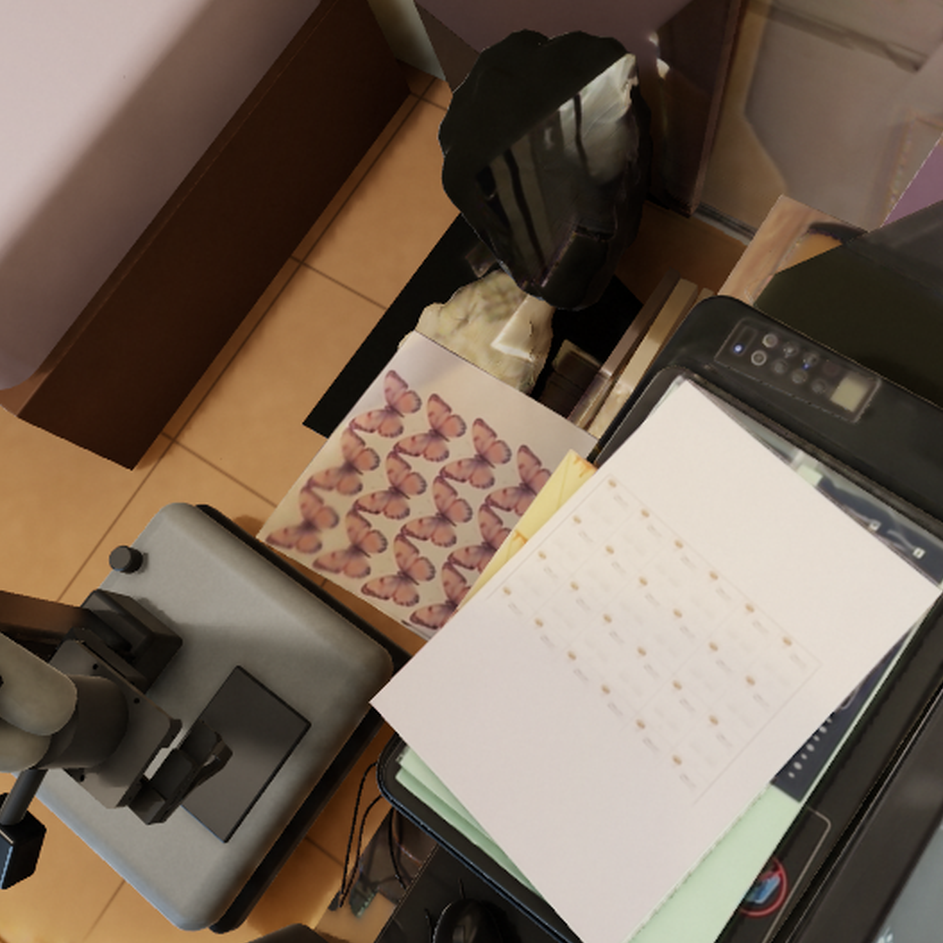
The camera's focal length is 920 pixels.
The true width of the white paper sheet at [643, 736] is 11.6 inches.
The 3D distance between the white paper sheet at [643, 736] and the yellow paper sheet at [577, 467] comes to 7.1 inches.
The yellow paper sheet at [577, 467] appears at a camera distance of 24.5 inches.
